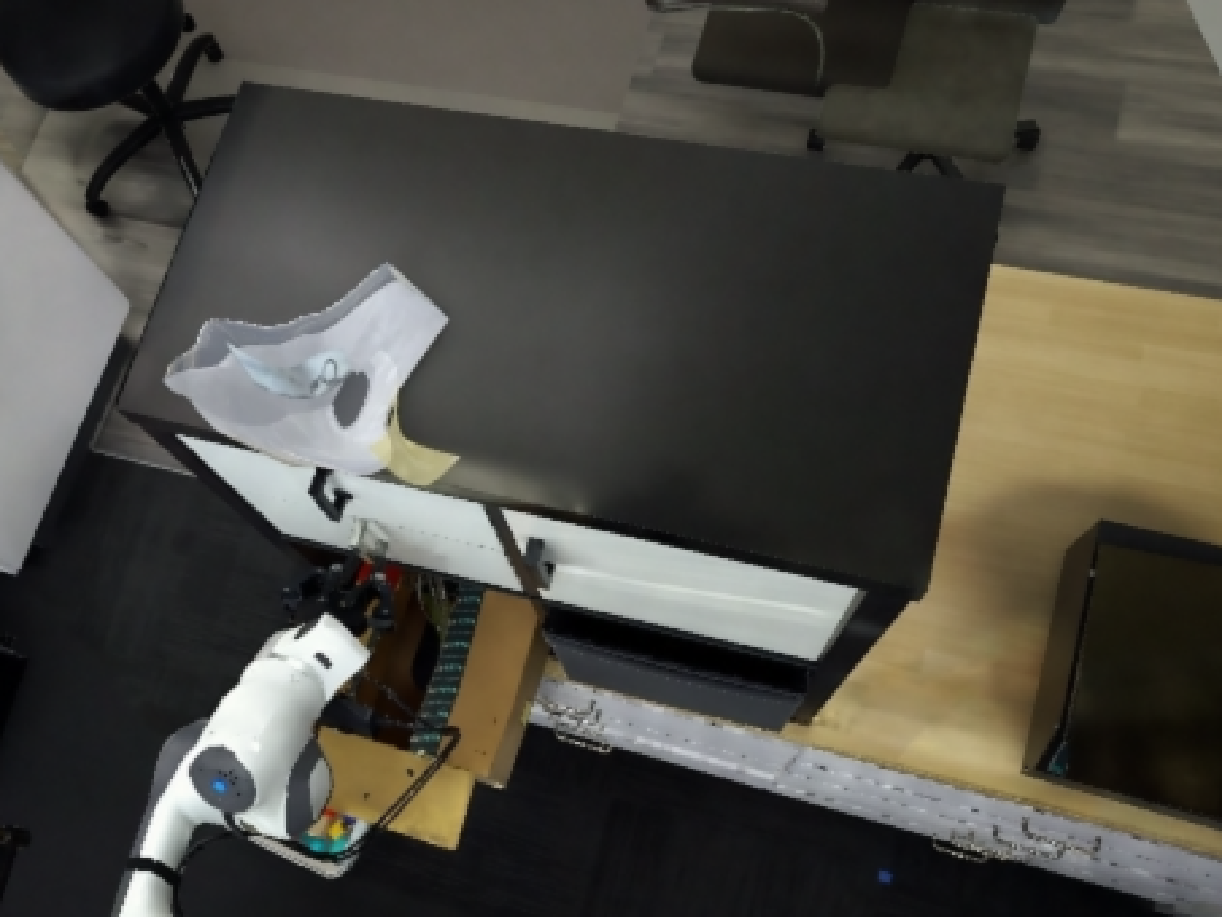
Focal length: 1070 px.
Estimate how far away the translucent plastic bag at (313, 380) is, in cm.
97.0
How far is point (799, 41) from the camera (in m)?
2.389
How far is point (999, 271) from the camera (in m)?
1.750
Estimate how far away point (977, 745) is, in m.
1.547
